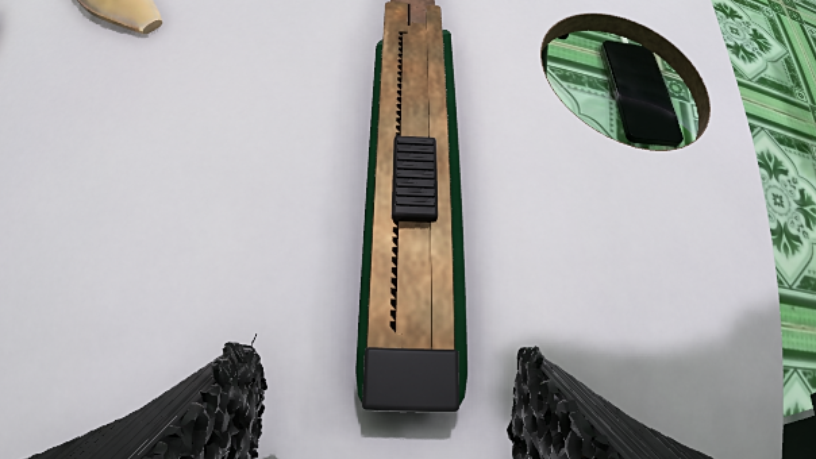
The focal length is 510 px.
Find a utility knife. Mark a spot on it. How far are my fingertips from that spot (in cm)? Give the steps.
Where the fingertips would meet: at (386, 377), depth ~ 9.3 cm
Utility knife: at (405, 362), depth ~ 11.9 cm
Ahead = object depth - fingertip depth = 11.9 - 9.3 = 2.6 cm
Right of the fingertips ~ 0.5 cm
Down from the fingertips ~ 0.7 cm
Straight-line distance = sqrt(ahead**2 + right**2 + down**2) = sqrt(2.6**2 + 0.5**2 + 0.7**2) = 2.7 cm
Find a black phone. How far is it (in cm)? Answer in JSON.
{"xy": [647, 116], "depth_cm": 50.0}
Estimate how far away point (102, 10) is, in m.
0.202
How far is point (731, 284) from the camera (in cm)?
14.3
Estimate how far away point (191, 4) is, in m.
0.212
